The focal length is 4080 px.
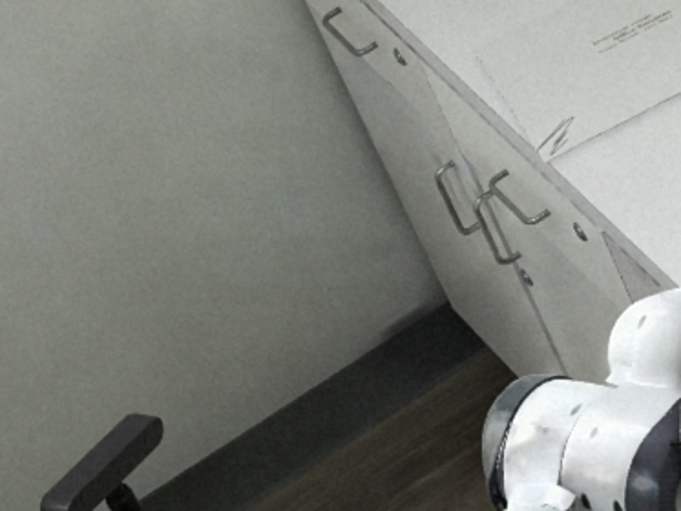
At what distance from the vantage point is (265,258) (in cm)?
534.9

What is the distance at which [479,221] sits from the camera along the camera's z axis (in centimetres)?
482.0

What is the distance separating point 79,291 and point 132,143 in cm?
21.3

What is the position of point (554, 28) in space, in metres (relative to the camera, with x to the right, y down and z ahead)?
(0.239, -0.255, 4.570)

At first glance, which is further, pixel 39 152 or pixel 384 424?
pixel 384 424

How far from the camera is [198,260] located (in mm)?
5303

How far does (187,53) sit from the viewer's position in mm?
5146

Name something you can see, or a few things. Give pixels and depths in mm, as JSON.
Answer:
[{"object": "large envelope", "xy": [563, 61], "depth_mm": 4521}]

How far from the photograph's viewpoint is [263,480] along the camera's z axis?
5.517 metres

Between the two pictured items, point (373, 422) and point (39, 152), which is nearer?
point (39, 152)

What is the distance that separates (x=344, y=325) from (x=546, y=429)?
7.442 ft

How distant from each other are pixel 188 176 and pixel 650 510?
216.9cm

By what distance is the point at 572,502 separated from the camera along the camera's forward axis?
3.171 m

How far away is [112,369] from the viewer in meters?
5.326

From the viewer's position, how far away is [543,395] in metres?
3.224

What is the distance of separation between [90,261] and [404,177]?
415 mm

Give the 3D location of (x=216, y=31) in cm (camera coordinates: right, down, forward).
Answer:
(-15.6, -28.2, 514.9)

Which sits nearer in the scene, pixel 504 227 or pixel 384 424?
pixel 504 227
